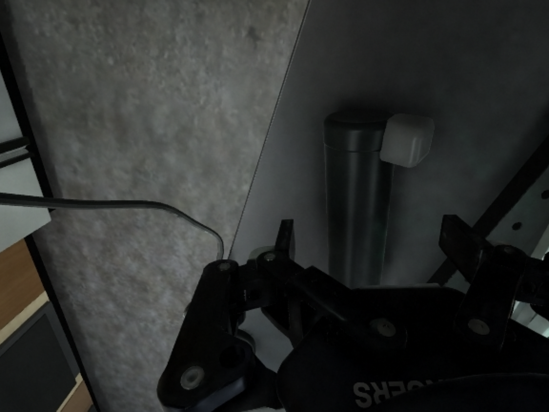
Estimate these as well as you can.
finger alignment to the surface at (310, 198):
33 mm to the left, 7 mm up.
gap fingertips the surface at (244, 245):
98 mm.
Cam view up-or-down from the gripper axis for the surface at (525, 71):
Up.
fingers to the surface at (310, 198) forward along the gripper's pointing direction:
25 mm.
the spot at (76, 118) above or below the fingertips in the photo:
Above.
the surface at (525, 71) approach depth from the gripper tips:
10 mm.
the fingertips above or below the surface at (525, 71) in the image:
Below.
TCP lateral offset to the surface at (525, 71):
85 mm to the right.
